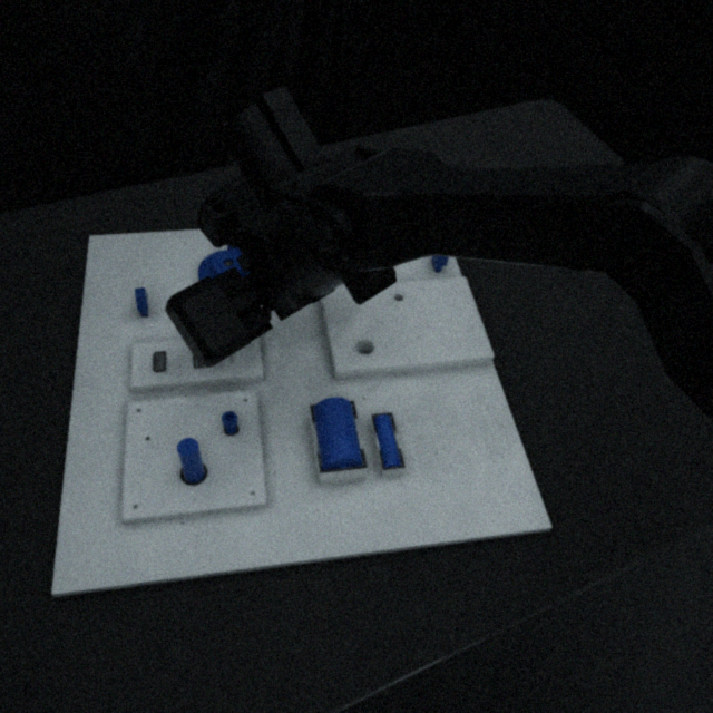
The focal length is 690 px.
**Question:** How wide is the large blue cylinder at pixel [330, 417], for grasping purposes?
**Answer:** around 32mm

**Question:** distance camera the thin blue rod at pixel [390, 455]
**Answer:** around 571mm

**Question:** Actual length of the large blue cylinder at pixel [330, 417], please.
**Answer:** around 61mm

